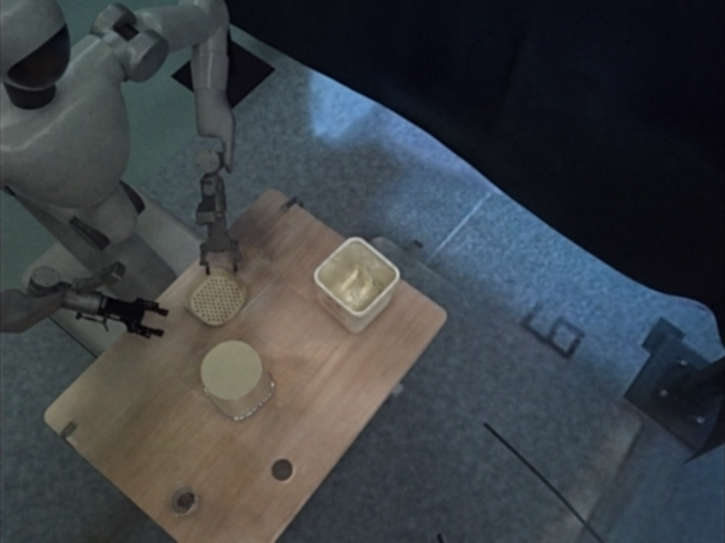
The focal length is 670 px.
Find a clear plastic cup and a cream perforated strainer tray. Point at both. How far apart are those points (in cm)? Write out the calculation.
Clear plastic cup: at (172, 509), depth ≈ 141.9 cm
Cream perforated strainer tray: at (227, 296), depth ≈ 168.1 cm
Difference in the image plane ≈ 44.3 cm
Depth difference = 168.1 - 141.9 = 26.2 cm
Total distance = sqrt(difference in the image plane^2 + depth difference^2) = sqrt(44.3^2 + 26.2^2) = 51.5 cm
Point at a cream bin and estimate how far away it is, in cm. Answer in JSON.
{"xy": [227, 386], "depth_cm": 145.6}
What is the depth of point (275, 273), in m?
1.717
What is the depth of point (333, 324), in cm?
166.5
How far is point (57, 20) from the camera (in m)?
1.014
